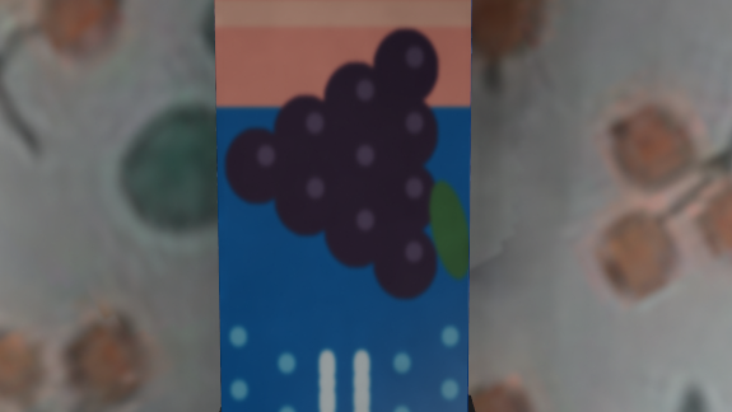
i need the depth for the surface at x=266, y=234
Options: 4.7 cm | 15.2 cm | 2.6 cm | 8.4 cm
15.2 cm
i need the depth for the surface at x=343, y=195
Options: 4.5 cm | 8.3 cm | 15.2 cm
15.2 cm
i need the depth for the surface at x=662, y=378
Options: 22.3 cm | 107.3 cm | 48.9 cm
22.3 cm
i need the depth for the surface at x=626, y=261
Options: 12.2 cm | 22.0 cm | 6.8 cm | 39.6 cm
22.0 cm
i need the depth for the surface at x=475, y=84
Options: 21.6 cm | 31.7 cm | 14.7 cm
21.6 cm
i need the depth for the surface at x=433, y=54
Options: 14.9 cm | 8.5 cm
14.9 cm
